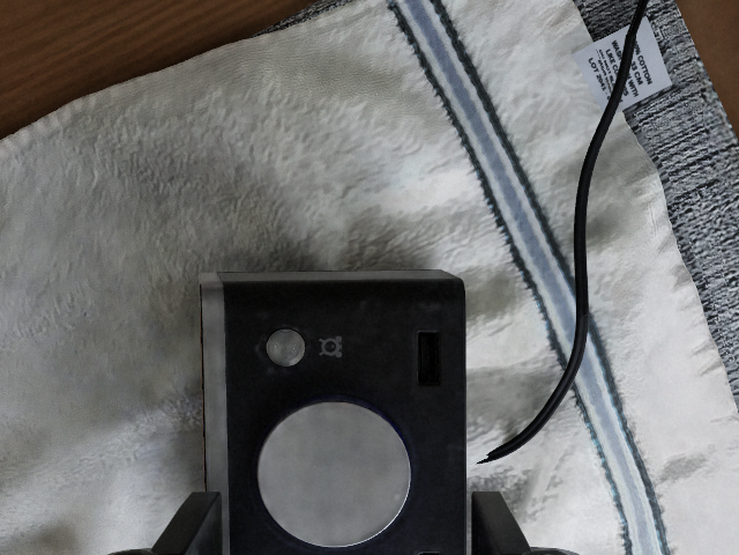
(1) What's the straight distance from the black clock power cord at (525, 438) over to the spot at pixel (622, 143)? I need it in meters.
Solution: 0.106 m.
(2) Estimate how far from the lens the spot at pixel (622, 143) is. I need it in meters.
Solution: 0.239 m.
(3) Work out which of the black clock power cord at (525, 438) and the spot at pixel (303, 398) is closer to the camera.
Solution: The spot at pixel (303, 398).
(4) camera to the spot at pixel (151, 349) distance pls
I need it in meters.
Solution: 0.241 m.
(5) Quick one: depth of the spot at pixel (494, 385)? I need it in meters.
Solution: 0.243 m.
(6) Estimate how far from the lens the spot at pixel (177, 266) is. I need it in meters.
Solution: 0.241 m.
